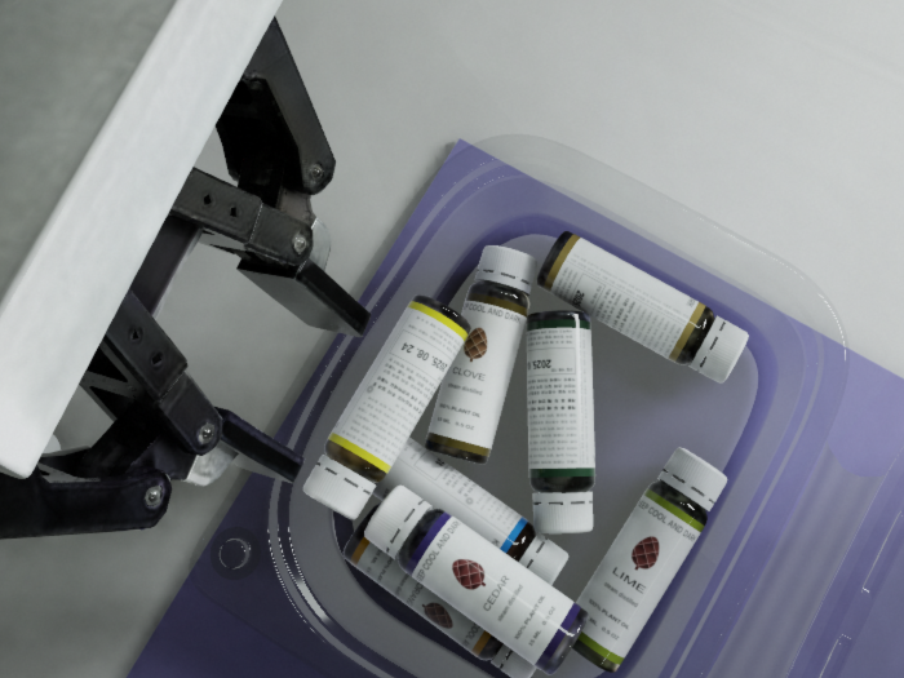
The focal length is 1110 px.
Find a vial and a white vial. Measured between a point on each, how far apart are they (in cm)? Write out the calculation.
Vial: pixel (497, 583), depth ≈ 36.1 cm
White vial: pixel (648, 313), depth ≈ 39.8 cm
Offset in the image plane ≈ 10.0 cm
Depth offset = 39.8 - 36.1 = 3.7 cm
Distance = √(offset in the image plane² + depth offset²) = √(10.0² + 3.7²) = 10.7 cm
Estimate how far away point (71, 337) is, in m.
0.131
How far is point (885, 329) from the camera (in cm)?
42.0
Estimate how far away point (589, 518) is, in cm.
39.0
